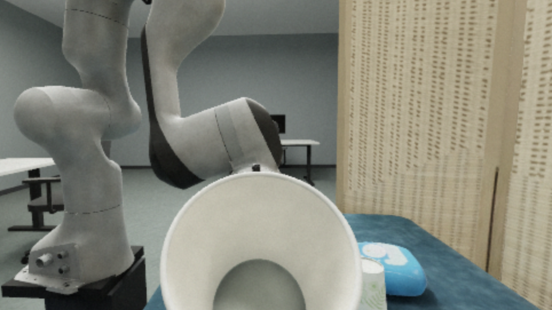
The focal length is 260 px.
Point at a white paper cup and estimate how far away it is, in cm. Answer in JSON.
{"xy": [291, 299], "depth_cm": 14.9}
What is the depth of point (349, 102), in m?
0.907
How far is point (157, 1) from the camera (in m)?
0.363
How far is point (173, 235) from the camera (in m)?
0.099
